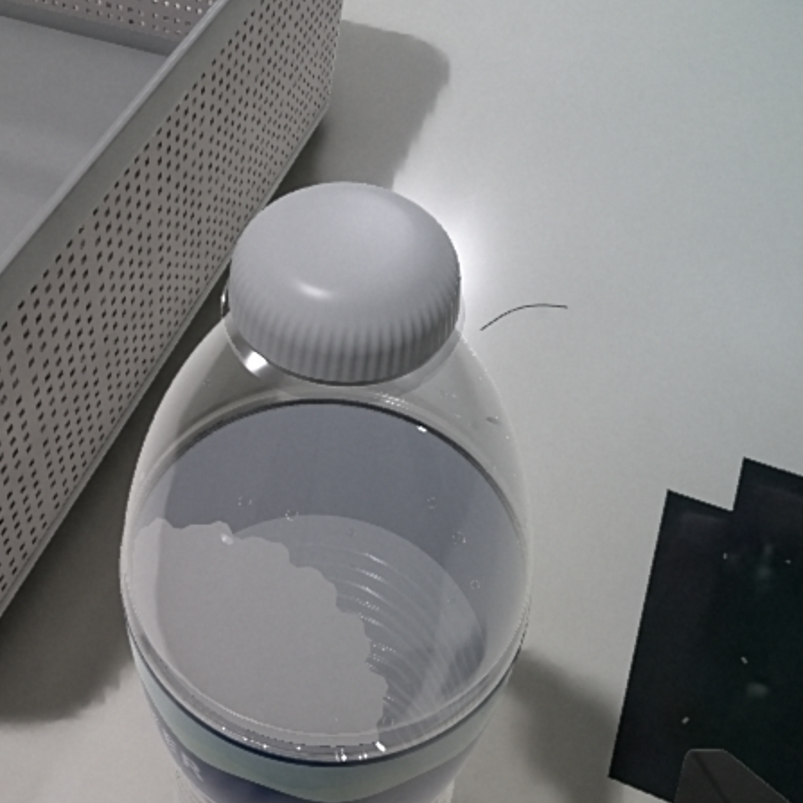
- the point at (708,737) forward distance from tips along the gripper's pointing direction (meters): 0.13
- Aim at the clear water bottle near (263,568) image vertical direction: up
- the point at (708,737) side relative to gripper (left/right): right
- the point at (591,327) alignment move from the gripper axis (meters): right: 0.11, down: 0.05
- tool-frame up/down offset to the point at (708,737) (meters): down: 0.11
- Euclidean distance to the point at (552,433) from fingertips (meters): 0.25
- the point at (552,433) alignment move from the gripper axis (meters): right: 0.09, down: 0.07
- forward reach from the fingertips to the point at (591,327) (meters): 0.26
